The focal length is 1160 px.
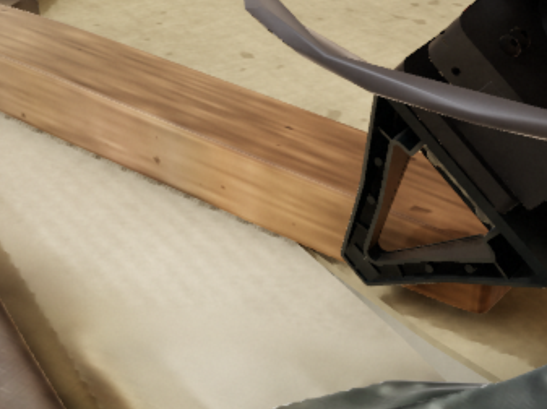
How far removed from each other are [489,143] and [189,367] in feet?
0.366

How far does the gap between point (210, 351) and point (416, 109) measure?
100 millimetres

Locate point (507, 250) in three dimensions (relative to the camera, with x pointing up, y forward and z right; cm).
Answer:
(-1.2, 31.3, 6.3)

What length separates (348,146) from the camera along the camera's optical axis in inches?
15.30

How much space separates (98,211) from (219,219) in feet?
0.141

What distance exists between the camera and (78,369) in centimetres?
33.5

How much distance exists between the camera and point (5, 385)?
28.6cm

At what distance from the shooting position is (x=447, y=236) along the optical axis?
34.8 cm

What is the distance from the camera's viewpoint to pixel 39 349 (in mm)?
342

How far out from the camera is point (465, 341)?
13.83 inches

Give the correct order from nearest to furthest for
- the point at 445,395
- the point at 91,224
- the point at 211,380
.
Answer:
the point at 445,395, the point at 211,380, the point at 91,224

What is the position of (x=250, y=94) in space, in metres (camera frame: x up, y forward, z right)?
(0.040, 0.419, -0.008)

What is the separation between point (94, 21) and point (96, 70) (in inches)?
4.64

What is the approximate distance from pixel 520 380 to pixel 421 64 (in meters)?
0.085

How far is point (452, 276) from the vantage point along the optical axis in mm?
332

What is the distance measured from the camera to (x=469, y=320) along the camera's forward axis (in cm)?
36.0

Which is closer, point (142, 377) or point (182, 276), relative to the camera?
point (142, 377)

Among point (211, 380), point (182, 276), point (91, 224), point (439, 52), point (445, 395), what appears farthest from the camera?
point (91, 224)

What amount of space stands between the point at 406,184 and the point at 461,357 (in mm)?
58

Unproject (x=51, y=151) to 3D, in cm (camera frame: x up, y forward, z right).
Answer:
(2.0, 43.9, -8.5)

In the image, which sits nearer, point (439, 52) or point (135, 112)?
point (439, 52)

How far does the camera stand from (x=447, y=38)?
0.282m

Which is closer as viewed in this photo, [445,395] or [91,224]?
[445,395]
